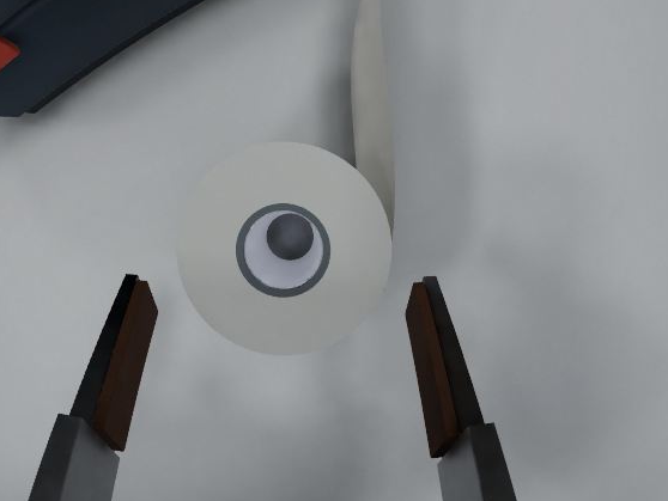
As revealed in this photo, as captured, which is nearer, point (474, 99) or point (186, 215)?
point (186, 215)

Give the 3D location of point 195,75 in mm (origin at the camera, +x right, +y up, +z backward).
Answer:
(-69, 86, -199)

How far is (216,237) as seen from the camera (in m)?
0.123

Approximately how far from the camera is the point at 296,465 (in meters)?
0.219

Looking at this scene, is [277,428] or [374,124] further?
[277,428]

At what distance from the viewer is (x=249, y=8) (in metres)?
0.198

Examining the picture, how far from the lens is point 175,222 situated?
0.670 ft

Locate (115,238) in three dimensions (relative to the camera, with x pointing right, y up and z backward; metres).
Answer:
(-0.109, 0.003, -0.203)

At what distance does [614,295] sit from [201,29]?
27.7 centimetres

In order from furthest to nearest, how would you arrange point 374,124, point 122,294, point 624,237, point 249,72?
point 624,237 > point 249,72 > point 374,124 > point 122,294

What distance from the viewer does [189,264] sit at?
123 millimetres

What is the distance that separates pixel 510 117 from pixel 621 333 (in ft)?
0.488

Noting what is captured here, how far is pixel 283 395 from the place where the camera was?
0.706 ft

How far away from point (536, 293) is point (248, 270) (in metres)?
0.167

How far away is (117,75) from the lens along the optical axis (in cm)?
19.6

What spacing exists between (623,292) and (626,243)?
2.9 centimetres

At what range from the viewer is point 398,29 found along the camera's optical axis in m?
0.205
